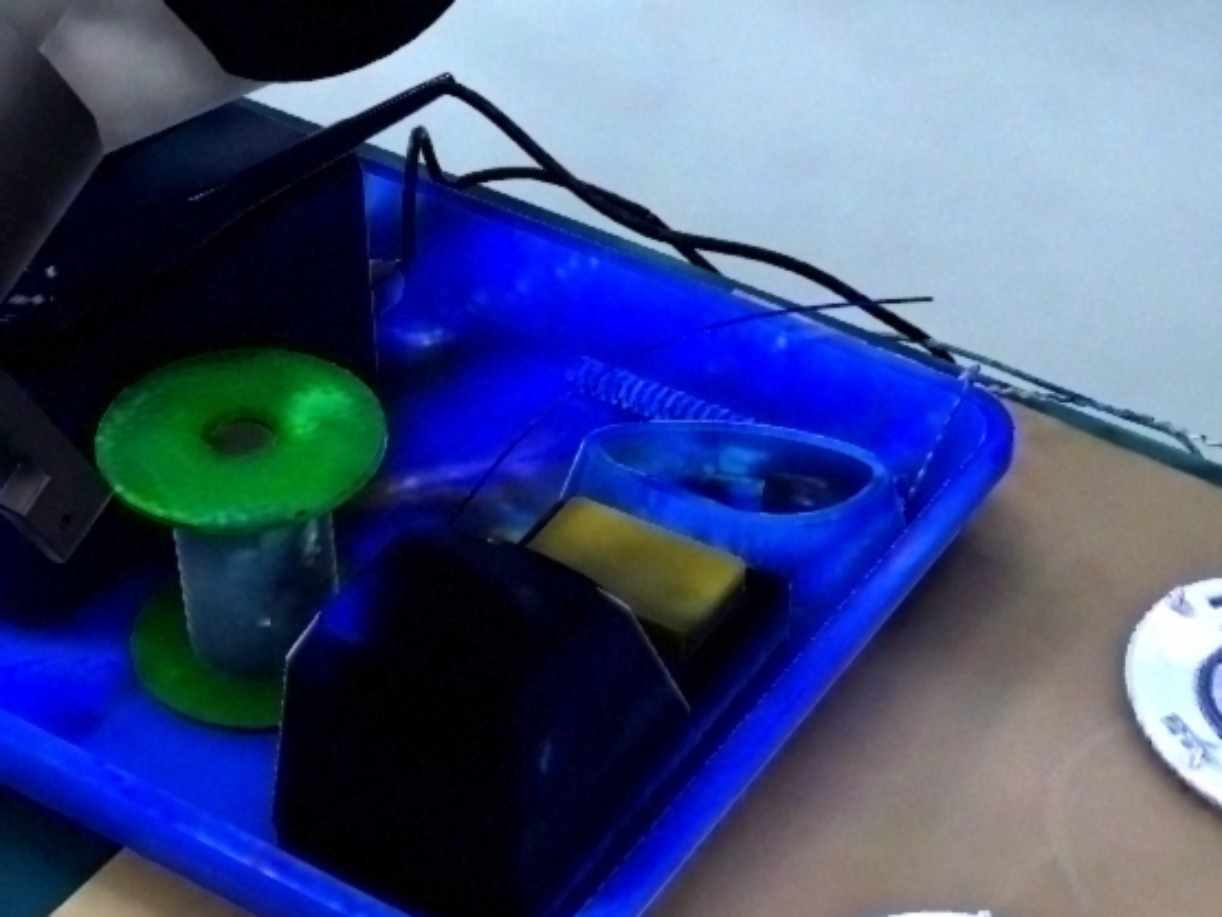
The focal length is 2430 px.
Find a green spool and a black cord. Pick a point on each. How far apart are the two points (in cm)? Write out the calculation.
Green spool: at (249, 480), depth ≈ 50.8 cm
Black cord: at (471, 97), depth ≈ 60.9 cm
Difference across the image ≈ 11.1 cm
Depth difference = 60.9 − 50.8 = 10.1 cm
Straight-line distance = √(difference across the image² + depth difference²) = √(11.1² + 10.1²) = 15.0 cm
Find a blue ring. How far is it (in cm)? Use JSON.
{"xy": [838, 524], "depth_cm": 57.0}
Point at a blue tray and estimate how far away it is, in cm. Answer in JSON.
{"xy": [84, 709], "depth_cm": 54.4}
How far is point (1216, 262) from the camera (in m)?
1.930
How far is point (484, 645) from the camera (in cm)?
46.7
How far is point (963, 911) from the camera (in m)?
0.518
